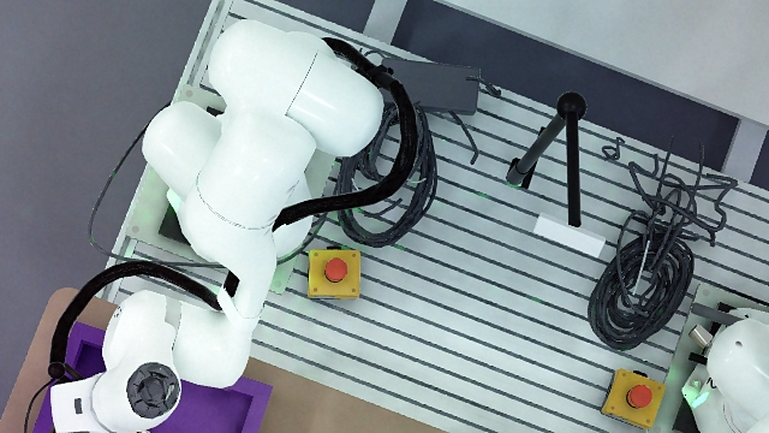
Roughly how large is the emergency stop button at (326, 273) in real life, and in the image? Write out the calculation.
Actual size ≈ 7.7 cm
Edges: (307, 273), (360, 273)
Apparent size = 360 − 307 = 53 px
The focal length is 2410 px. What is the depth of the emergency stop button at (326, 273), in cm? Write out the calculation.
Distance from the camera = focal length × actual size ÷ apparent size = 2410 × 7.7 ÷ 53 = 350.1 cm
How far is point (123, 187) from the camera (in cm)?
434.4
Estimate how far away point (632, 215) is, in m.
3.610
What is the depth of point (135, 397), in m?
3.012
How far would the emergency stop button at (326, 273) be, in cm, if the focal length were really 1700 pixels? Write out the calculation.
Distance from the camera = focal length × actual size ÷ apparent size = 1700 × 7.7 ÷ 53 = 247.0 cm
